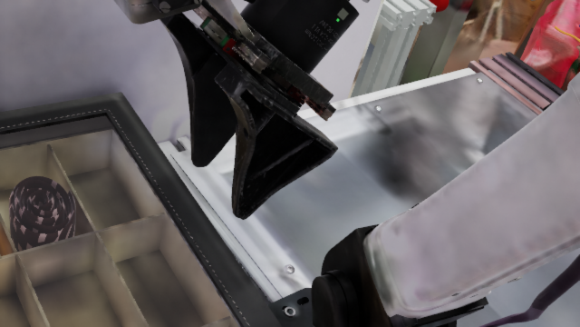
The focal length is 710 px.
nearer item, the surface at <75, 90> vs the surface at <391, 242>: the surface at <391, 242>
closer: the surface at <128, 113> or the surface at <200, 235>: the surface at <200, 235>
nearest to cam (the surface at <287, 118>|the surface at <101, 40>): the surface at <287, 118>
the surface at <24, 113> z-depth: 55.7 cm
spatial distance the surface at <391, 242> to the surface at <75, 90>: 32.1 cm
real distance the surface at <101, 40> to the surface at <200, 235>: 18.7 cm
